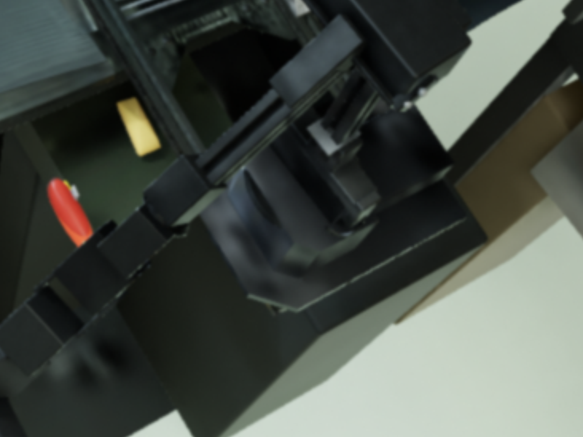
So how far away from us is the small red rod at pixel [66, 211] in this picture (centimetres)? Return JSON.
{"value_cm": 101.0}

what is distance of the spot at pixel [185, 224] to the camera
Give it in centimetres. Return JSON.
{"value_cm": 75.6}

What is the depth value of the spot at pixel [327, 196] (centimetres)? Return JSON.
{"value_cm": 93.6}

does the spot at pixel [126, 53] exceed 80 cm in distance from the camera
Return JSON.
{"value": true}

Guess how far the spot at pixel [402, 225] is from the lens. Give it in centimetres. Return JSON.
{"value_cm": 104.6}

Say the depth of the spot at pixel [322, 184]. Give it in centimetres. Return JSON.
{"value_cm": 93.1}

